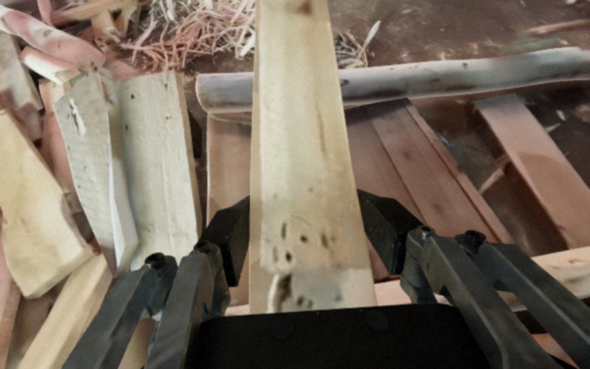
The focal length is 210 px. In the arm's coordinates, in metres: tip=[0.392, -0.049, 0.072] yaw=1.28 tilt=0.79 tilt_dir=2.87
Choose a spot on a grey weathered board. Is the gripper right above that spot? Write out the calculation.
Grey weathered board: pixel (76, 119)
Where the gripper would land: (302, 227)
Error right in the image ≈ -0.245 m
Error up in the image ≈ 0.131 m
Image right, in the arm's axes = (cos(yaw), sin(yaw)) = (cos(1.28), sin(1.28)) = (0.287, 0.958)
Image up, in the arm's axes = (-sin(yaw), cos(yaw)) = (-0.958, 0.287)
Move = error right × image right + error up × image up = -0.245 × (0.287, 0.958) + 0.131 × (-0.958, 0.287) = (-0.196, -0.197) m
Goal = tip + move = (0.392, -0.049) + (-0.196, -0.197) = (0.196, -0.246) m
Distance to move = √((-0.196)² + (-0.197)²) = 0.278 m
Lined up (within 0.02 m)? 0.278 ≥ 0.02, so no
